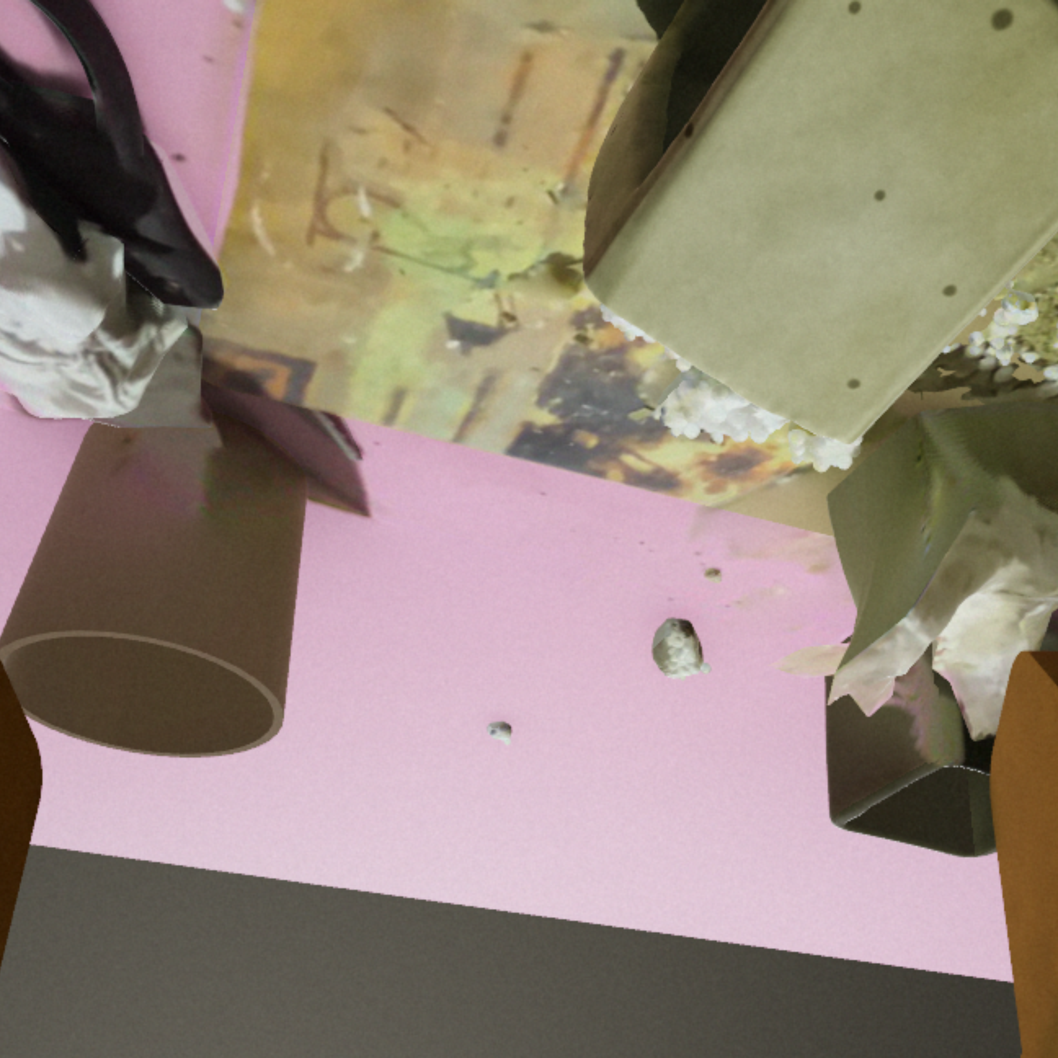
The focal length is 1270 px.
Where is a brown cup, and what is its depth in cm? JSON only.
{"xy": [124, 583], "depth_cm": 35.5}
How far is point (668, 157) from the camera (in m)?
0.218
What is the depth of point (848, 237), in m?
0.220
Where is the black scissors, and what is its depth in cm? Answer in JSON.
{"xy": [59, 151], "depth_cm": 29.7}
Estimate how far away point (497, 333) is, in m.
0.361
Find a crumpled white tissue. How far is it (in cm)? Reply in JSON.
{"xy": [40, 340], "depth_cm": 32.3}
